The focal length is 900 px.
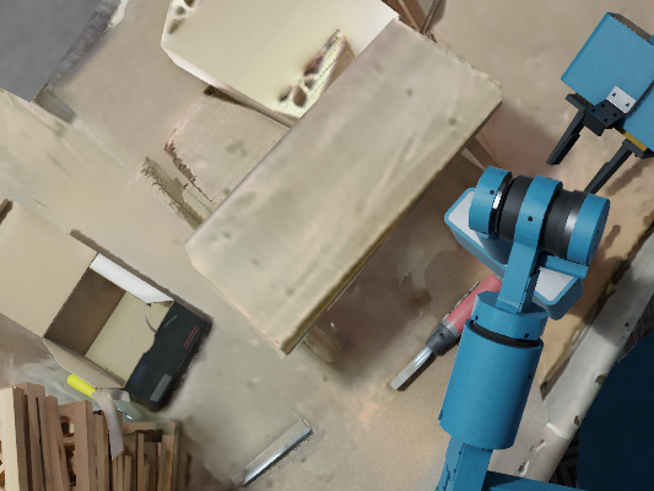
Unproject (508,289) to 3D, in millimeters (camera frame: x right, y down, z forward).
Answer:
(148, 36, 739)

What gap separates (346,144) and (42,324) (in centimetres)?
46.0

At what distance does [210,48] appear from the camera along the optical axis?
1293mm

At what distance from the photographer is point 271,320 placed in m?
0.997

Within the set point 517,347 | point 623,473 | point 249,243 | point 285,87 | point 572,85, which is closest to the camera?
point 517,347

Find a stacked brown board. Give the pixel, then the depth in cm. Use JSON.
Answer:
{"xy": [155, 485], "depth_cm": 113.4}

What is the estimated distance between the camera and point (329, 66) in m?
1.234

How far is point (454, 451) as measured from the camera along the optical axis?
0.791 m

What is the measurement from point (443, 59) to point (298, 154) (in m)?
0.200

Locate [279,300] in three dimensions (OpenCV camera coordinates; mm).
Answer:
(-53, 61, 1003)

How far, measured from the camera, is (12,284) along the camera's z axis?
1150mm

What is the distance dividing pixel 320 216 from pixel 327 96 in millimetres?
151

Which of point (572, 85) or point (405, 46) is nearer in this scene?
point (572, 85)

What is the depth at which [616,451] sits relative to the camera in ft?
4.939

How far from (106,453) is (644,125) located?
699 millimetres

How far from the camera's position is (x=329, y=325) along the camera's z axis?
1.067 m

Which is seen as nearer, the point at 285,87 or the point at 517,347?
the point at 517,347

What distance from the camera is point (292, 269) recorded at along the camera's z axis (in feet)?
3.314
